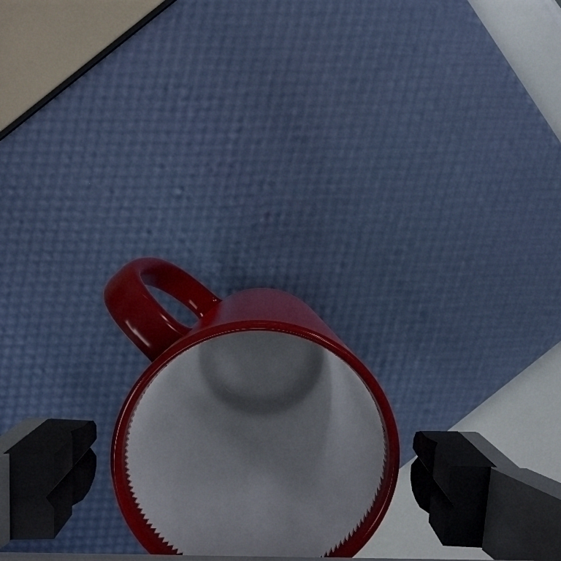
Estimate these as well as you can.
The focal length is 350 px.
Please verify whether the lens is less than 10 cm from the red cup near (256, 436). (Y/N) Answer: N
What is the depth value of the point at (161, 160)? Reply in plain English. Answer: The depth of the point at (161, 160) is 16.8 cm.
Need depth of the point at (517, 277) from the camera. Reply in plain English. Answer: In this image, the depth of the point at (517, 277) is roughly 18.0 cm.
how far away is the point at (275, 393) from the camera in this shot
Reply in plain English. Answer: The camera is separated from the point at (275, 393) by 17.7 cm.
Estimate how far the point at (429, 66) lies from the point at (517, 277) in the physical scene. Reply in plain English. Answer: Between the point at (517, 277) and the point at (429, 66), the distance is 11.3 cm.
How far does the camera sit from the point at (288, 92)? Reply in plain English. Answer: Along the camera's viewing axis, the point at (288, 92) is 16.7 cm out.
